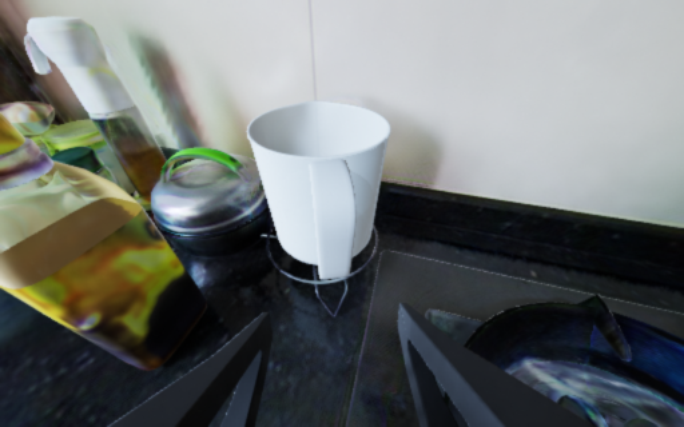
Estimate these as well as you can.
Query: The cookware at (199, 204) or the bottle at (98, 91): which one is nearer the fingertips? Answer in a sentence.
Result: Go with the cookware.
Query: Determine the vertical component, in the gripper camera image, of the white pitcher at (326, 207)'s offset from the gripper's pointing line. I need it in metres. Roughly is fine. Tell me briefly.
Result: Roughly 0.04m up.
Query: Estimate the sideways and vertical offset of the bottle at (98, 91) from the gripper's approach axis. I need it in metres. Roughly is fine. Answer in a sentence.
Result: Move the gripper 0.28m left and 0.12m up.
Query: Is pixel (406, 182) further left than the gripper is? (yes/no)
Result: No.
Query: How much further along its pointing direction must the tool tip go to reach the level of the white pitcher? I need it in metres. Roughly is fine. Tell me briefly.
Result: 0.05m.
